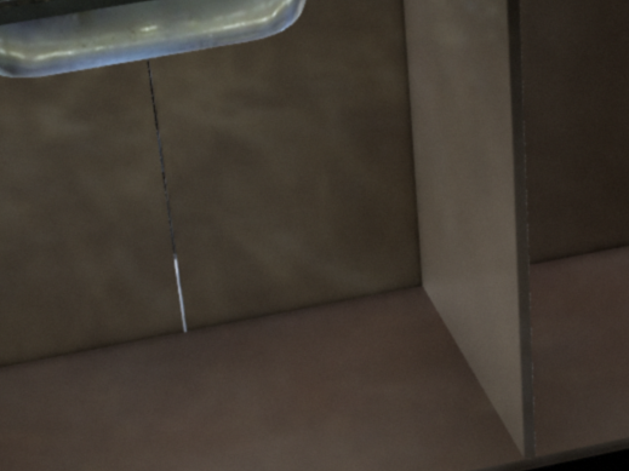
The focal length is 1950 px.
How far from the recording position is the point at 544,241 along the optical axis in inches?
124.63

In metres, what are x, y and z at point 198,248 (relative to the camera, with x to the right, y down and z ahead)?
(-0.181, 0.021, 3.024)

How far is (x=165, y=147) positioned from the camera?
2.932 meters

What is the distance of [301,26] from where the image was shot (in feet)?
9.493

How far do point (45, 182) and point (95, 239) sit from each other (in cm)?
12.5

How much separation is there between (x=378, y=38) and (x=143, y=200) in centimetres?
43.3

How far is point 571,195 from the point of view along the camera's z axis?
3.137 meters

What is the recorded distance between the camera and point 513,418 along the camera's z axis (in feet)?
8.929

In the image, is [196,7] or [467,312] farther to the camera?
[467,312]

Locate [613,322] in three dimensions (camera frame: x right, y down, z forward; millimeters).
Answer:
(462, 135, 2998)

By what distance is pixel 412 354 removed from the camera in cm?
296.8

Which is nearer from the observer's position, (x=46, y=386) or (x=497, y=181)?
(x=497, y=181)

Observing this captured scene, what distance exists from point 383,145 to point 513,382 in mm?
505

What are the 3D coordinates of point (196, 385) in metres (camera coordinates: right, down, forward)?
(-0.178, 0.227, 2.941)

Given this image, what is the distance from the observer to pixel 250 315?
3.100m

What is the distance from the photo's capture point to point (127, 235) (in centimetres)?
298.5

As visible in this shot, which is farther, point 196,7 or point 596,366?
point 596,366

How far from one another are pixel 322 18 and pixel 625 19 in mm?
484

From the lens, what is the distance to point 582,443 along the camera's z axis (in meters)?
2.725

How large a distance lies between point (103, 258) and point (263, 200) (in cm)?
26.2

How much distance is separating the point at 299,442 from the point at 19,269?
0.526 m
